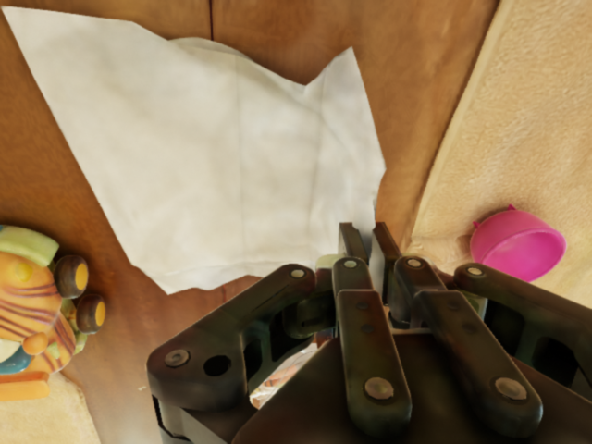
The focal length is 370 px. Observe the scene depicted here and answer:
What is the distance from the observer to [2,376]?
0.835ft

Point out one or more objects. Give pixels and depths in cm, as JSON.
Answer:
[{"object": "pink cup", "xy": [532, 249], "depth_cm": 27.9}, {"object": "white tissue sheet", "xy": [141, 117], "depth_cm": 19.7}]

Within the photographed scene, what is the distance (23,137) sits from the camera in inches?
7.95

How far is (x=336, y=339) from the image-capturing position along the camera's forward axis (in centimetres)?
9.5

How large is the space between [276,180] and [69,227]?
14.5 centimetres

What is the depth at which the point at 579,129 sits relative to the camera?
231 millimetres

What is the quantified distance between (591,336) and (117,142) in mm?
220

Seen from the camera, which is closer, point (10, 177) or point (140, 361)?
point (10, 177)

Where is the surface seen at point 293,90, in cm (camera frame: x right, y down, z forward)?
(-0.1, -6.2, 17.4)

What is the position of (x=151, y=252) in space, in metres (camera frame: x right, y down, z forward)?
(-0.103, 0.022, 0.260)

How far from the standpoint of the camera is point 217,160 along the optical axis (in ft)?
0.711

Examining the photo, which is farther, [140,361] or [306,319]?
[140,361]

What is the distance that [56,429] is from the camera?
0.410 meters

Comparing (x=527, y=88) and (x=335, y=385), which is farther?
(x=527, y=88)

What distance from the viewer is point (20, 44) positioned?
170 mm

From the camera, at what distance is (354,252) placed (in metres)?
0.139

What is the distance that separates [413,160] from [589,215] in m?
0.161
